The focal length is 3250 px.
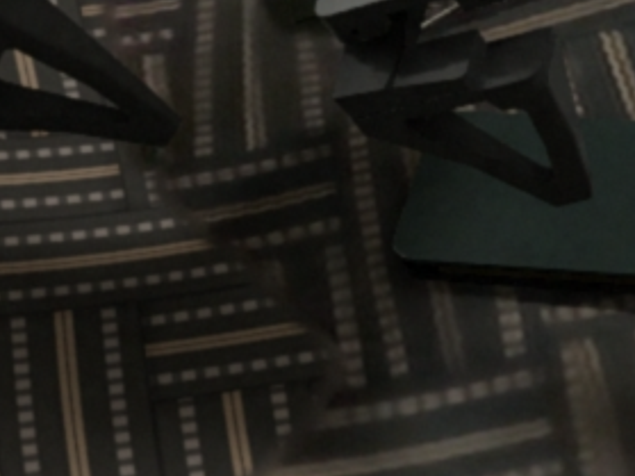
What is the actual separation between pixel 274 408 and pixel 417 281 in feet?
0.23

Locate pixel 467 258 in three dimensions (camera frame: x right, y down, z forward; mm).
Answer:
(49, 7, 1057)

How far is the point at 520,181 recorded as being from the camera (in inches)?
39.33

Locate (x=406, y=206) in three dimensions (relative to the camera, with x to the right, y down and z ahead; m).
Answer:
(0.029, -0.011, 1.079)

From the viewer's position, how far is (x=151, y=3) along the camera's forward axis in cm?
121.9

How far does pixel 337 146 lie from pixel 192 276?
7.8cm

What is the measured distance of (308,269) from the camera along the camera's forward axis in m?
1.08

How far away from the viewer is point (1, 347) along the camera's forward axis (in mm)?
1063

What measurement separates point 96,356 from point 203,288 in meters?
0.05

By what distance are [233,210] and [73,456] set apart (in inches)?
4.95

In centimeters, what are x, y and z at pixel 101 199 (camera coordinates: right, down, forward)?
(-7.4, -1.3, 112.4)

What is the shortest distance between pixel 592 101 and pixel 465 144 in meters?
0.14

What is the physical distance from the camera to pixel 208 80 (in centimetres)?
117.5

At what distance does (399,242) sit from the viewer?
106.8 centimetres

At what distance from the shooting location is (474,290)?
3.483 feet

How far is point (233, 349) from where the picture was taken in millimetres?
1058

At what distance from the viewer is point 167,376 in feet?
3.44
